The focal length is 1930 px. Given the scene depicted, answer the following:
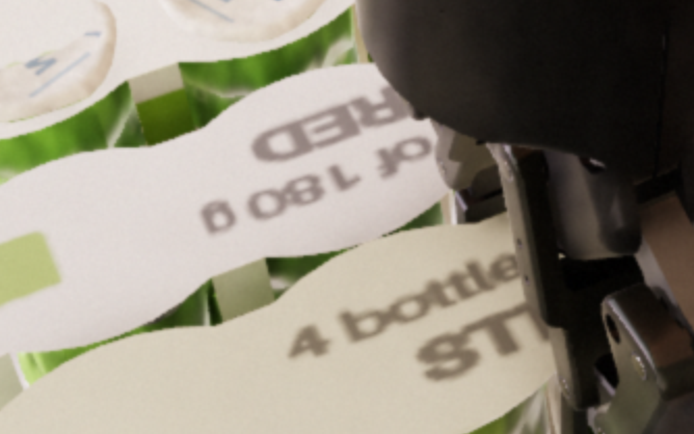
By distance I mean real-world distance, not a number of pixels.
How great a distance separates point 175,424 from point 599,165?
0.405 ft

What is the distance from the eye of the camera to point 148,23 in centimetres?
50.6

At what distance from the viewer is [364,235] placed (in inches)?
18.19

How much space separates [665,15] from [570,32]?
16 mm

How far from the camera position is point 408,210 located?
465mm

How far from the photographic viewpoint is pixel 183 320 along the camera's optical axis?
45.9 cm

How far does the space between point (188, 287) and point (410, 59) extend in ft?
0.476

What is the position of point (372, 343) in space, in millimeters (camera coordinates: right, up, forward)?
(6, -28, 420)

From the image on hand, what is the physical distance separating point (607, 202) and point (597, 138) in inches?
0.69

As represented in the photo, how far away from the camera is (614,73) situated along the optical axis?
0.312 meters

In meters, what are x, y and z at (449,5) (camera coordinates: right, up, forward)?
(0.016, 0.034, 0.307)

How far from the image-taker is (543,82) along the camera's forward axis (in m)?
0.314

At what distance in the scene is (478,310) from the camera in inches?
16.62

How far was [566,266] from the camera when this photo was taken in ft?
1.261

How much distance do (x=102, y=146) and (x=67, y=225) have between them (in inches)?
1.64

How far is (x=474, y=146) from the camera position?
1.328ft

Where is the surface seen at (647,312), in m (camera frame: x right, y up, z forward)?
(0.053, -0.017, 0.339)

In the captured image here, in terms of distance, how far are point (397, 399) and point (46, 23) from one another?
0.159 meters
